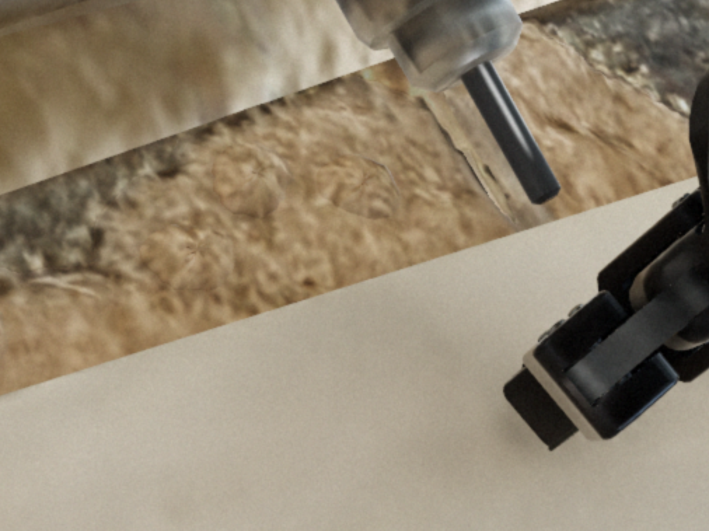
(1) Which of the spot at column 681, row 493 and the spot at column 659, row 355 is at the front, depth-wise?
Solution: The spot at column 681, row 493 and the spot at column 659, row 355 differ in depth, and the closer of them is the spot at column 659, row 355.
(2) I'd like the distance from the camera to the spot at column 48, row 520. In centimeters, please.
Solution: The spot at column 48, row 520 has a depth from the camera of 67.2 cm.
(3) what's the real distance the spot at column 262, row 439 to the spot at column 48, row 520
In centimeters, please.
Solution: A straight line from the spot at column 262, row 439 to the spot at column 48, row 520 would be 6.5 cm long.
